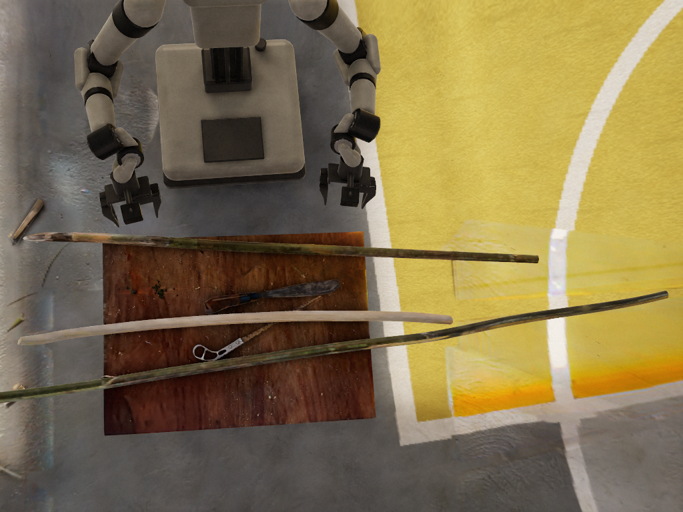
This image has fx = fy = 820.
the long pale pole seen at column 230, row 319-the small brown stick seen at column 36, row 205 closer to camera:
long pale pole
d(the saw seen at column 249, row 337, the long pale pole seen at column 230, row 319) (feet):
0.2
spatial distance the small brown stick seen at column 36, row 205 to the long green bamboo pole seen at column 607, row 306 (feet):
6.2
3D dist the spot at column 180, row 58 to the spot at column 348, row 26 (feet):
3.3
